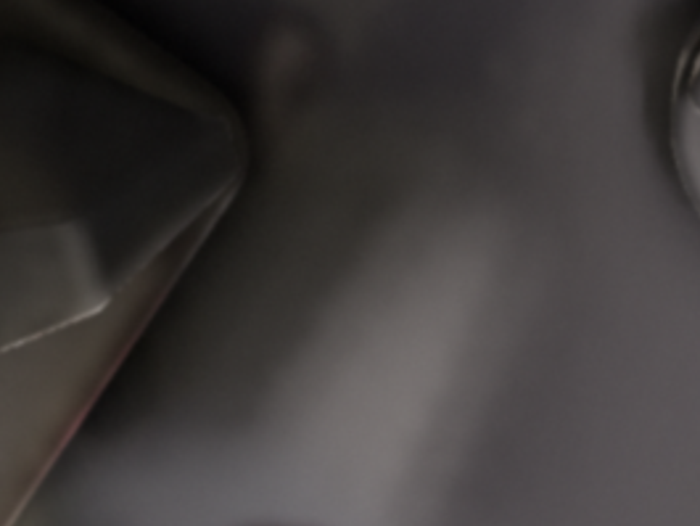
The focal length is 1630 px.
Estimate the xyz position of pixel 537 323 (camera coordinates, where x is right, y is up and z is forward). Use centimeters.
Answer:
(2.8, -0.9, 24.5)

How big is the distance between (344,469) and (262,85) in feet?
0.212

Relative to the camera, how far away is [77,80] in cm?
23.1

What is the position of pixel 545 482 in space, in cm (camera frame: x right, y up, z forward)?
(3.1, -3.4, 25.5)

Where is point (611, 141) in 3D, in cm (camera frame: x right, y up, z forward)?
(3.7, 1.7, 22.9)

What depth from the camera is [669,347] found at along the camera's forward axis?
0.787ft

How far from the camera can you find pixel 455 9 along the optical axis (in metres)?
0.228

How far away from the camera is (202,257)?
0.841 feet

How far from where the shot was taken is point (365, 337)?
0.833 feet

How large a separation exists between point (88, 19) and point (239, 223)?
0.038m

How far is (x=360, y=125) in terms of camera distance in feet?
0.786

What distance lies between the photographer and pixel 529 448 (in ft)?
0.832

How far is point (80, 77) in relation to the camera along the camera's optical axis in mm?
232

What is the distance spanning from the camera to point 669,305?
237mm
